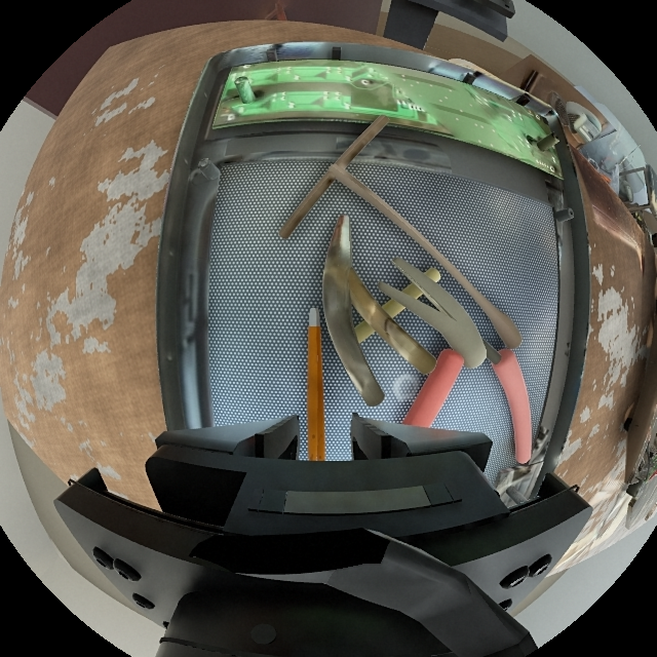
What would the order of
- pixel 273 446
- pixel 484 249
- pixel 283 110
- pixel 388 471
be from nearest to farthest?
pixel 388 471
pixel 273 446
pixel 283 110
pixel 484 249

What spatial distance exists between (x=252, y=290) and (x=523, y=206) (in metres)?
0.180

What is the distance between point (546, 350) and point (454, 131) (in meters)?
0.153

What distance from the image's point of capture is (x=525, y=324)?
5.36 inches

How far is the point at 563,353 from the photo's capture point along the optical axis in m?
0.136

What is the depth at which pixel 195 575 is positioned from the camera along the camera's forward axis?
0.071 feet

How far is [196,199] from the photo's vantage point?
0.124 metres

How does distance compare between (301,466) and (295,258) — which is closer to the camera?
(301,466)

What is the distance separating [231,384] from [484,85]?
0.902 ft

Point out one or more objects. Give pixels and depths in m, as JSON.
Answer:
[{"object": "olive-brown pliers", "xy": [345, 295], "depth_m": 0.118}, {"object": "red handled pliers", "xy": [449, 317], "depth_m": 0.119}, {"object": "orange tweezers", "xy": [314, 385], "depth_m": 0.129}]

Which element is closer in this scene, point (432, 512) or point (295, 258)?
point (432, 512)

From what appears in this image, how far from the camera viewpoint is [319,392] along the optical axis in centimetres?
13.3

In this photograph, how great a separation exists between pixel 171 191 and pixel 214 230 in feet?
0.112

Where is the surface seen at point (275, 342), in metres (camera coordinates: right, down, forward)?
(-0.028, 0.007, 0.135)

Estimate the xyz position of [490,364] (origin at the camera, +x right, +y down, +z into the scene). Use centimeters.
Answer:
(9.8, 2.2, 13.8)

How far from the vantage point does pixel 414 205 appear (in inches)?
5.08

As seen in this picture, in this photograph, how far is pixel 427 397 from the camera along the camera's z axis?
12.6cm

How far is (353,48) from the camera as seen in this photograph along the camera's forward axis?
4.08 inches
